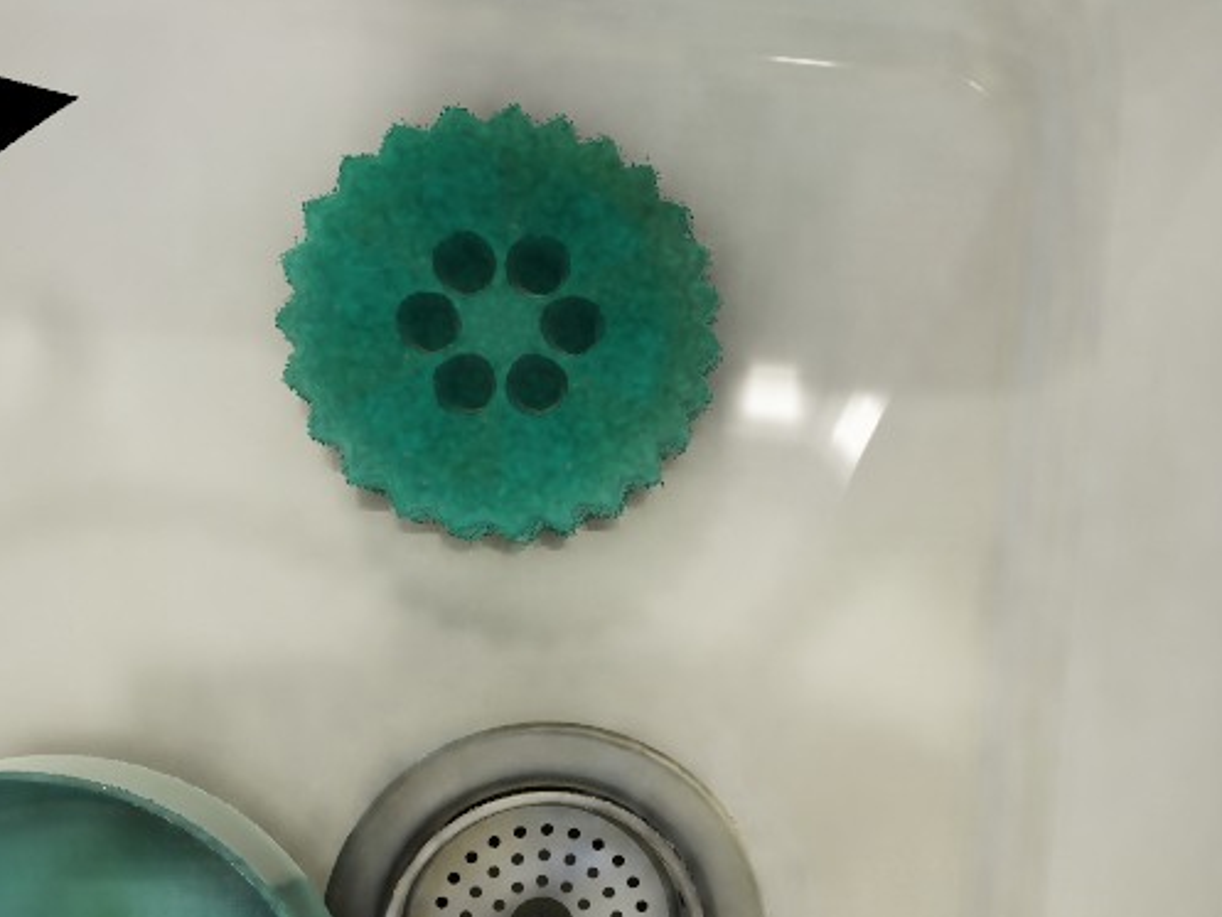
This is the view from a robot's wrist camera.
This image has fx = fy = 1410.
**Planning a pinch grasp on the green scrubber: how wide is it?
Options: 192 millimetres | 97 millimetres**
97 millimetres

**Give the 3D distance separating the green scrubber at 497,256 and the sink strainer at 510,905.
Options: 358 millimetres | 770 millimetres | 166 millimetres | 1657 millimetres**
166 millimetres

